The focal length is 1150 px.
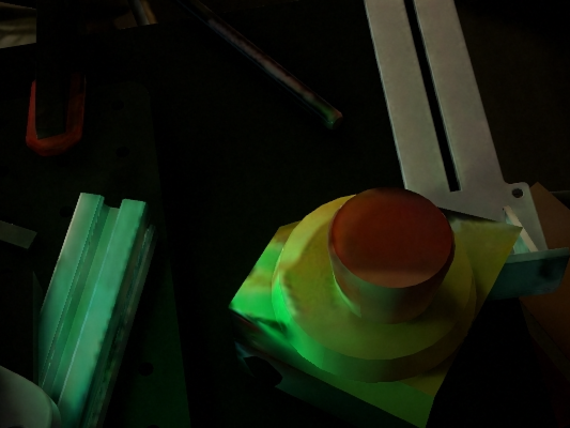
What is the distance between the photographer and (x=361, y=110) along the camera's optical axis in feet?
1.663

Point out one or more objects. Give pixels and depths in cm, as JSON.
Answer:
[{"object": "pen", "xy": [311, 101], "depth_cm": 50.0}, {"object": "emergency stop button", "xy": [393, 260], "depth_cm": 35.5}]

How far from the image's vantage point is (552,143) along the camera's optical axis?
1.482 meters

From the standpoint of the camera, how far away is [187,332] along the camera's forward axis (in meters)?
0.453

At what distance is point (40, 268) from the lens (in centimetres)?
45.6

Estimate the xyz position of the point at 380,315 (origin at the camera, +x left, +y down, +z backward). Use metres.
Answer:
(-0.031, 0.032, -0.369)

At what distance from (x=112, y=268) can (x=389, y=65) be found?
166 mm

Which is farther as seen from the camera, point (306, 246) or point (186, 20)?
point (186, 20)

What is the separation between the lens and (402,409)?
0.396 meters

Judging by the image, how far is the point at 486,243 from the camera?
409 millimetres

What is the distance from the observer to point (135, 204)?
1.444ft

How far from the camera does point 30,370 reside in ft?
1.301

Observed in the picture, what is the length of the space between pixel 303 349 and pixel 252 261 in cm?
8.9

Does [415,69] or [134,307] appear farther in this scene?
[415,69]

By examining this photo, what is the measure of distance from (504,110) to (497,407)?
112.1cm

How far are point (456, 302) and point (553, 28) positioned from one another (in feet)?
4.176

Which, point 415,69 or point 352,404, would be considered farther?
point 415,69

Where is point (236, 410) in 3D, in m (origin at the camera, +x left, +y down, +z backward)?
(0.018, 0.075, -0.435)
